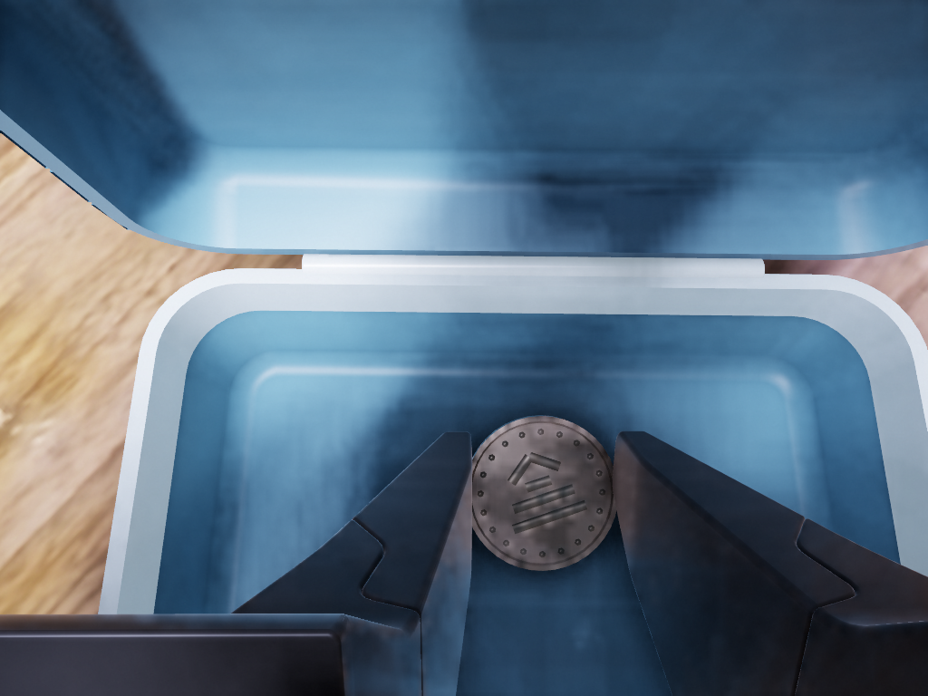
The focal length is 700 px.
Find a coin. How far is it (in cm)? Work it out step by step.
Position in the image: (527, 498)
Opposite edges: (544, 416), (544, 570)
Span in pixels = 570 − 416 = 154 px
True span ≈ 2.4 cm
Depth = focal length × true span / span in pixels = 700 × 2.4 / 154 = 10.9 cm
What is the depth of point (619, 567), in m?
0.123
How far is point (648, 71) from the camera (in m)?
0.085
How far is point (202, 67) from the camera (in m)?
0.085
